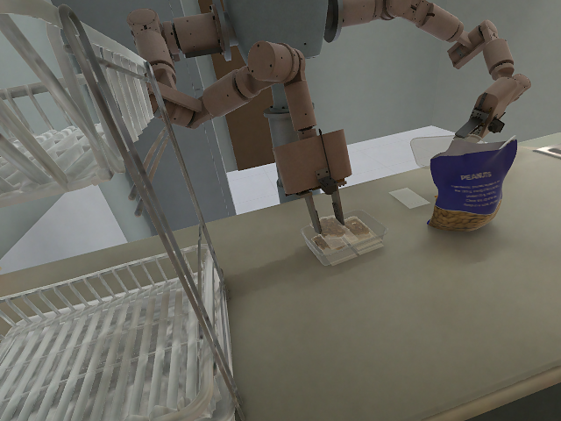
greater camera distance (the clear plastic container at (374, 224), the blue peanut pouch at (469, 167))	the clear plastic container
greater camera distance (the flat white rectangle at (412, 203), the surface at (470, 158))	the flat white rectangle at (412, 203)
greater camera distance (the white dish drying rack at (39, 177), the surface at (110, 1))	the surface at (110, 1)
greater camera distance (the surface at (22, 53), the surface at (214, 403))	the surface at (214, 403)
greater camera distance (the surface at (161, 308), the surface at (149, 93))	the surface at (149, 93)
the clear plastic container at (374, 224) to the flat white rectangle at (412, 203) straight line	17 cm
